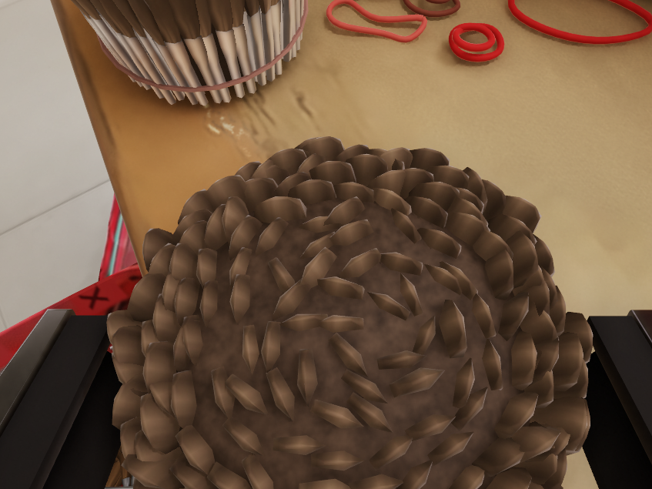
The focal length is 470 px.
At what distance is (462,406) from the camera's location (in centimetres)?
7.0

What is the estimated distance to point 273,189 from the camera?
0.085 metres

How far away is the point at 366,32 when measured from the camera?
15.7 centimetres

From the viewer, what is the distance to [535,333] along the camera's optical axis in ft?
0.245

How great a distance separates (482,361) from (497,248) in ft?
0.061

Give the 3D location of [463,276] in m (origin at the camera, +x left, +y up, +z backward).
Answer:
(-0.022, -0.005, -0.075)

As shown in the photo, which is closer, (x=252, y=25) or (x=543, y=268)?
(x=543, y=268)

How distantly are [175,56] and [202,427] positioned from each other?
9.7cm

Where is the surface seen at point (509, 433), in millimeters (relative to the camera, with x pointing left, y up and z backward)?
(-27, -27, -68)

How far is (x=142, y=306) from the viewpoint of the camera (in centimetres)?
7.8

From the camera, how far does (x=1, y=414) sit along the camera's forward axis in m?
0.070

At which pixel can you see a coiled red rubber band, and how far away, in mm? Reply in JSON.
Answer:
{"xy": [485, 28], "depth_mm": 150}

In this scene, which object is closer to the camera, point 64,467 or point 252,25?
point 64,467

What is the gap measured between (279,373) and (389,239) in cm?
2.9

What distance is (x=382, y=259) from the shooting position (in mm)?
78

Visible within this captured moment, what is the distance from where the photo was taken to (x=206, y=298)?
0.076m

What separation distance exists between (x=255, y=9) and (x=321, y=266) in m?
0.081
